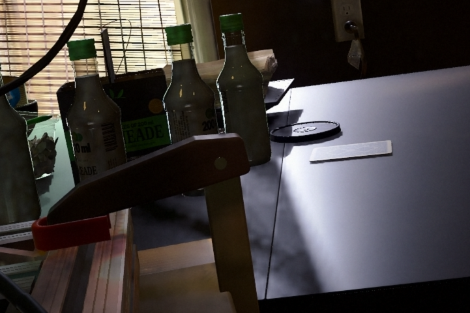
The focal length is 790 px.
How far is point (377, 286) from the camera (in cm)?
49.5
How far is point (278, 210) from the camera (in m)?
0.69
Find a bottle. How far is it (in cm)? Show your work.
Position in the image: (239, 116)
Edges: (232, 31), (252, 166)
Size in pixels = sqrt((252 - 232)^2 + (166 - 31)^2) = 136 px
True size ≈ 14.7 cm
Distance = focal length * true size / size in pixels = 790 * 14.7 / 136 = 85.4 cm
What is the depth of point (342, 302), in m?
0.50
